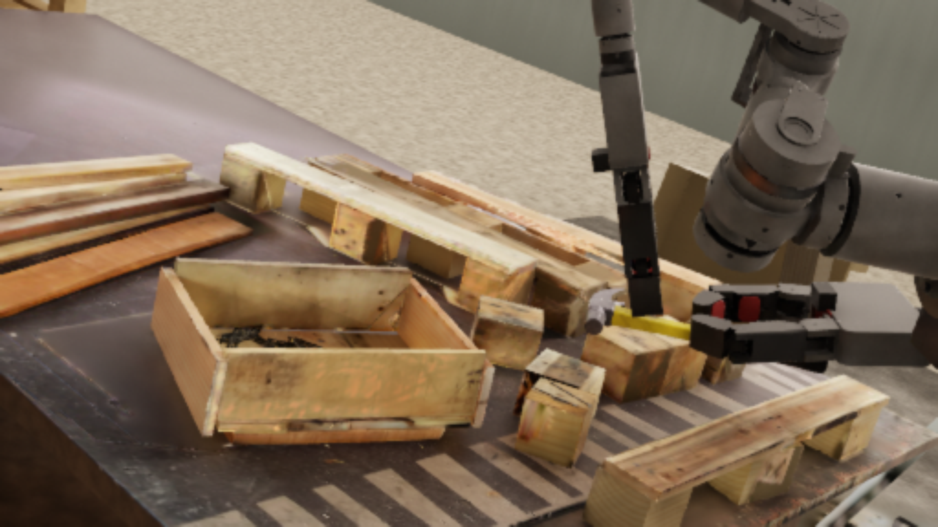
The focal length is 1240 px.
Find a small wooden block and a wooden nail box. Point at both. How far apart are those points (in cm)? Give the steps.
Small wooden block: pixel (561, 421), depth ≈ 152.0 cm
Wooden nail box: pixel (193, 297), depth ≈ 158.0 cm
Offset in the image plane ≈ 48.7 cm
Depth offset = 158.0 - 152.0 = 6.0 cm
Distance = √(offset in the image plane² + depth offset²) = √(48.7² + 6.0²) = 49.1 cm
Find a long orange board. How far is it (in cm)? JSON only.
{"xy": [136, 251], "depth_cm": 183.0}
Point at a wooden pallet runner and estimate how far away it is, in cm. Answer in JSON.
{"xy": [570, 238], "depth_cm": 216.0}
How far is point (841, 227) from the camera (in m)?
1.164
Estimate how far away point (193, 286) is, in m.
1.574
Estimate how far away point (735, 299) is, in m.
1.612
